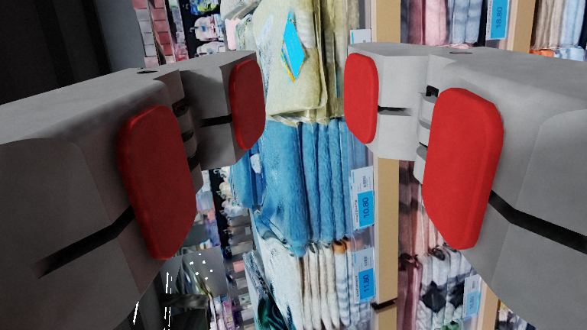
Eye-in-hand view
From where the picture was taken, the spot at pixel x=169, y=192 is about 6.5 centimeters away.
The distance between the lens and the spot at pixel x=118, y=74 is 8.3 centimeters.
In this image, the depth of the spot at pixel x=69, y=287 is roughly 4.8 centimeters.
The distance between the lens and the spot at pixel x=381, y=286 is 49.8 centimeters.
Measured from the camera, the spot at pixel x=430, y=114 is 8.5 centimeters away.
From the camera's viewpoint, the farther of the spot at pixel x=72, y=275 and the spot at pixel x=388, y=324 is the spot at pixel x=388, y=324.
